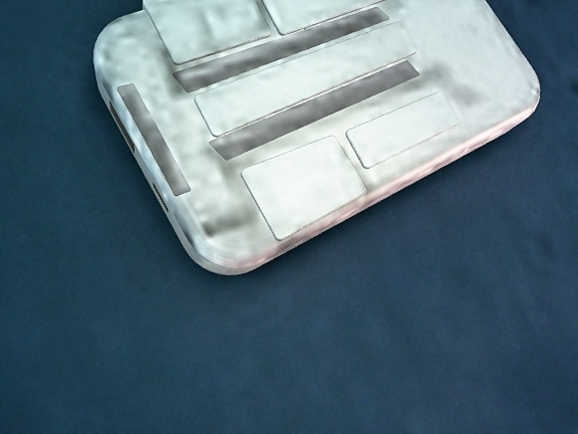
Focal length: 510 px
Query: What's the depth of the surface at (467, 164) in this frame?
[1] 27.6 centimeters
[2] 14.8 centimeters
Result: [2] 14.8 centimeters
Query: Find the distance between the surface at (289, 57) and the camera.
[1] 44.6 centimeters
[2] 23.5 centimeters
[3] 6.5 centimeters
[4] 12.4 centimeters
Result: [4] 12.4 centimeters
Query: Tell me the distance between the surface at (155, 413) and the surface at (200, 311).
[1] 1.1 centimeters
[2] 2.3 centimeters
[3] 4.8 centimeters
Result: [2] 2.3 centimeters
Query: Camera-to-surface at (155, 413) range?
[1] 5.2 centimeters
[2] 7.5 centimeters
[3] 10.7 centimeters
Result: [3] 10.7 centimeters
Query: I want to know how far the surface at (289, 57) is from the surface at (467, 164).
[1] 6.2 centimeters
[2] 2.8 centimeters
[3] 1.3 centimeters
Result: [1] 6.2 centimeters
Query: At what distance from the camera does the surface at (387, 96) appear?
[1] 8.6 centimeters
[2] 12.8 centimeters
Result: [2] 12.8 centimeters
